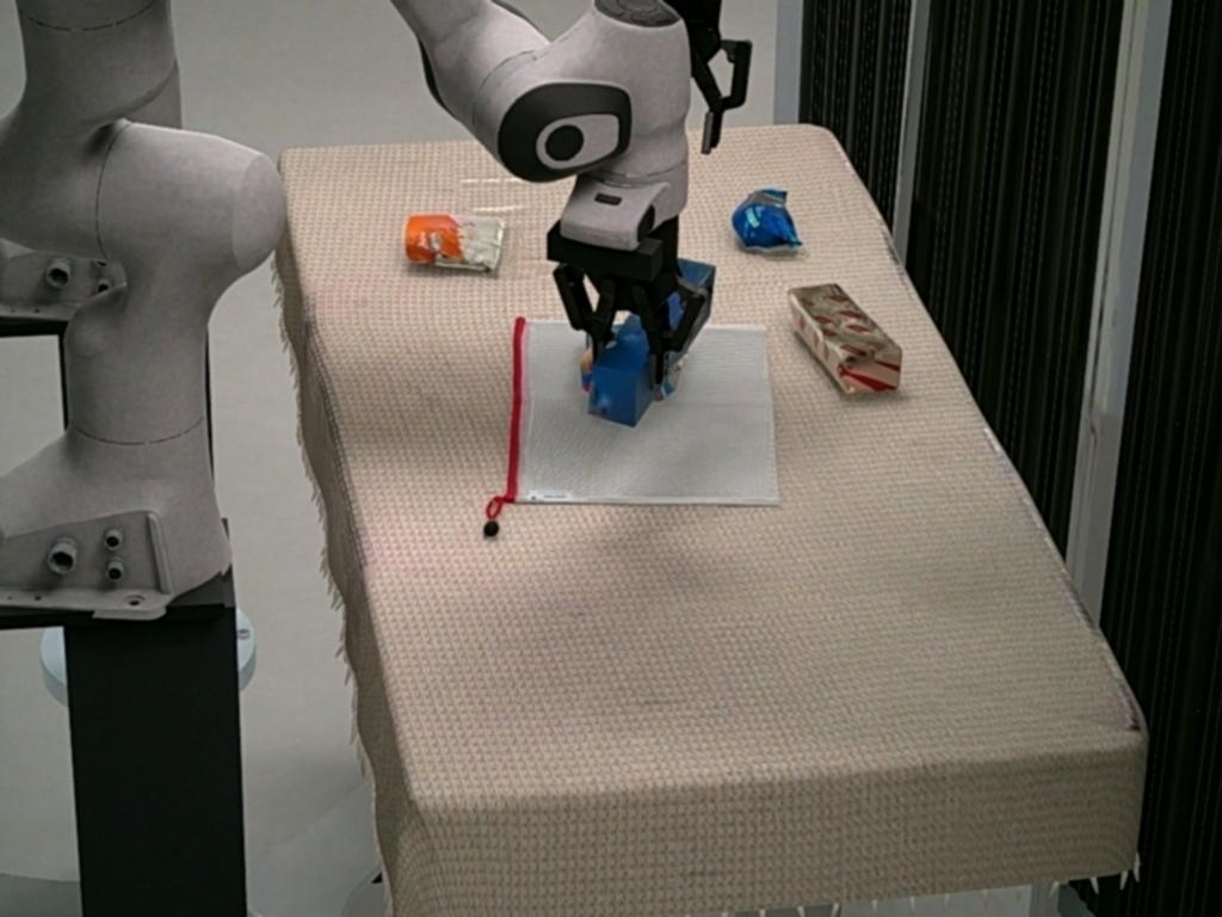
- For the rounded rectangular box located at x=864, y=343, is its width over 0.075 m?
[A] No
[B] Yes
- A
